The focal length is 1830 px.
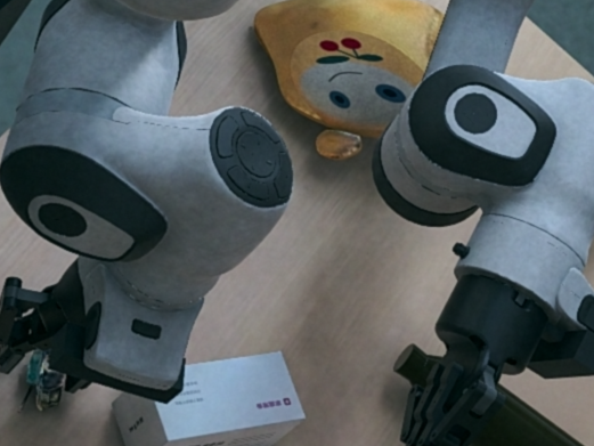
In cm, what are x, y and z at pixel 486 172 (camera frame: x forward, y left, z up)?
(136.1, -14.1, 3.7)

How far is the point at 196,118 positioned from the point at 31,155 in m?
0.106

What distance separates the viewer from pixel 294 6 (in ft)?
5.608

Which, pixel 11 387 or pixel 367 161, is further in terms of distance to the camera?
pixel 367 161

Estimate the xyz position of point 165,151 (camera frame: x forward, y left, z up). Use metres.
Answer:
(1.141, 0.082, 0.045)

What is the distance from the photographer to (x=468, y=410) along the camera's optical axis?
1309 millimetres

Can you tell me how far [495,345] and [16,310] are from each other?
34.7cm

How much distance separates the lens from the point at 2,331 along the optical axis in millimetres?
1338

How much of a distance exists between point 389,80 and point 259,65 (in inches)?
4.97

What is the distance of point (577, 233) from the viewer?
1.370 metres

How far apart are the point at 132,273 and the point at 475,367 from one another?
27.3cm

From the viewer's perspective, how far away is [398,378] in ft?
5.301

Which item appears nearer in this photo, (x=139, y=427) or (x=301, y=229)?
(x=139, y=427)

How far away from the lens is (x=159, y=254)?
1.190 m

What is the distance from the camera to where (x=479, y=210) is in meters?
1.770

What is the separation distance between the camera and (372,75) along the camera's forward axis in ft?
5.494

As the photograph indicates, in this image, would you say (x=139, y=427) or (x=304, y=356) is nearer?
(x=139, y=427)
